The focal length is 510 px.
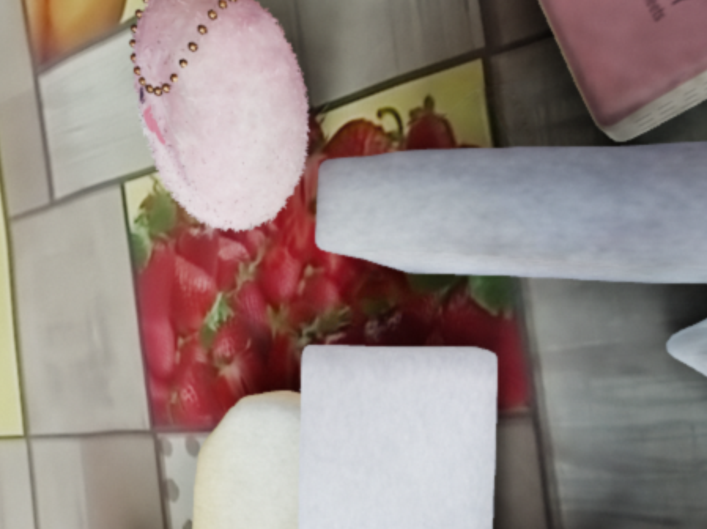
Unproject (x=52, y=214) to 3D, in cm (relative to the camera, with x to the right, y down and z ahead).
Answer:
(-13.5, -2.1, 25.0)

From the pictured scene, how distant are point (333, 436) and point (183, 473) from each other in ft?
0.360

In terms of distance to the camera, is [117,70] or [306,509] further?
[117,70]

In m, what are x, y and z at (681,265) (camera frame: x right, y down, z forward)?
(0.055, 0.000, 0.081)

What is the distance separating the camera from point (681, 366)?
120mm

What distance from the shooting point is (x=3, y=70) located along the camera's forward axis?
26.8 centimetres

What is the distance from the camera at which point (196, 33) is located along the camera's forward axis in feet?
0.445

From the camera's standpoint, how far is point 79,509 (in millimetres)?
236

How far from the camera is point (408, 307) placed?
0.522 feet

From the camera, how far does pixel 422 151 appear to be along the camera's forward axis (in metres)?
0.103

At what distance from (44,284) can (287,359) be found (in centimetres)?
13.9

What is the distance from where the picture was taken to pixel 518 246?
9.2 centimetres

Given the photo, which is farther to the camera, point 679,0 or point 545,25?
point 545,25

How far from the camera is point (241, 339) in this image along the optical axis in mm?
194

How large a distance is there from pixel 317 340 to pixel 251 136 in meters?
0.071

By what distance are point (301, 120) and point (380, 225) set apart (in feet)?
0.191

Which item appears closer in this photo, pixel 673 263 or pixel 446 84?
pixel 673 263
